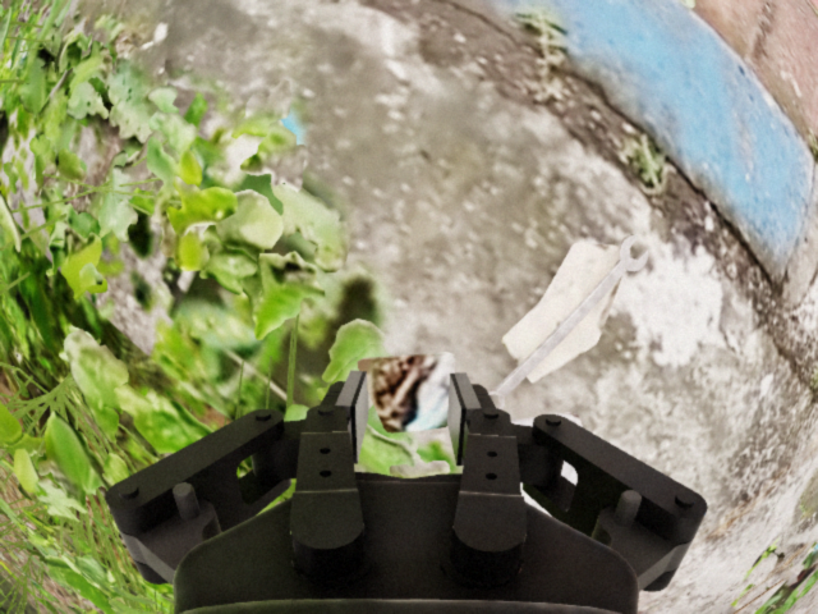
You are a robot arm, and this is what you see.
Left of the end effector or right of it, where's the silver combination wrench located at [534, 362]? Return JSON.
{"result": "right"}

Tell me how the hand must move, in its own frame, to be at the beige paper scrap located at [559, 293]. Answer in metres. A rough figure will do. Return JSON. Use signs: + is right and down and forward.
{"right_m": 0.09, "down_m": -0.03, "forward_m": 0.08}

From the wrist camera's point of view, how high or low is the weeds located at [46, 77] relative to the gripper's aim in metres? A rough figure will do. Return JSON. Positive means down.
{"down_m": -0.21}

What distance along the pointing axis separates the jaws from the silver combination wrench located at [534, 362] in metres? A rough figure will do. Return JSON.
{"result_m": 0.07}

